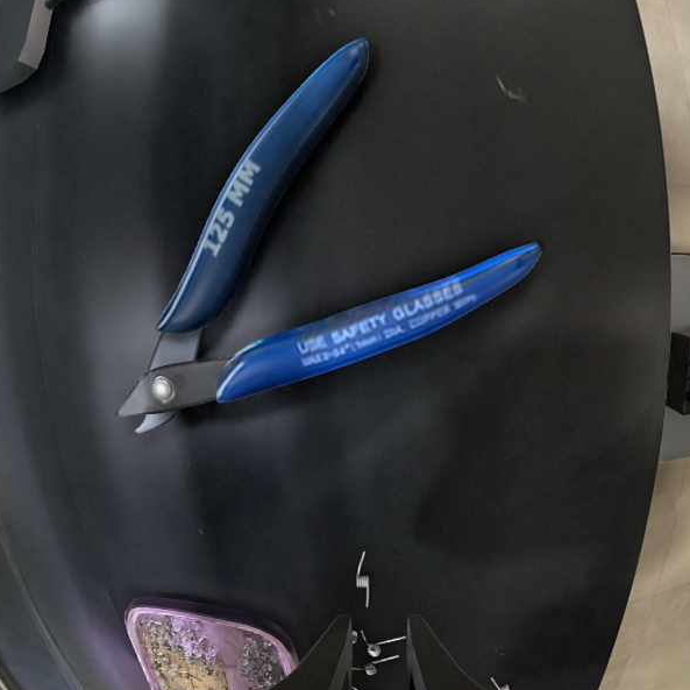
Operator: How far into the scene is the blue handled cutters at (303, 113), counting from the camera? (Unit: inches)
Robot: 4.2
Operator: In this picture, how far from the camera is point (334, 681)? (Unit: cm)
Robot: 6.9
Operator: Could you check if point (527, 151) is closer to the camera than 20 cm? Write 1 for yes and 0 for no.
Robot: 1
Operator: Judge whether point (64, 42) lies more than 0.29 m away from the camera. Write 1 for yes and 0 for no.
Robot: 0
